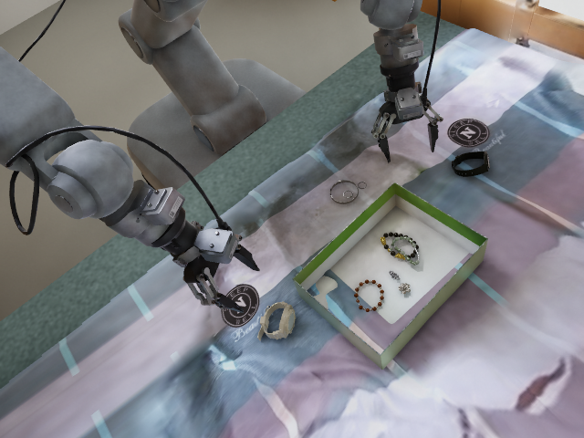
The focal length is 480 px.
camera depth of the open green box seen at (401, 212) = 939 millimetres
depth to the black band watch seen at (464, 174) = 949 millimetres
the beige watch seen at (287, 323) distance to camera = 815 millimetres
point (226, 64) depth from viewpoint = 1729 millimetres
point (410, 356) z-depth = 773 millimetres
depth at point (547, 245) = 835 millimetres
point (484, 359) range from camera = 741 millimetres
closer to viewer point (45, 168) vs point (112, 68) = Point (45, 168)
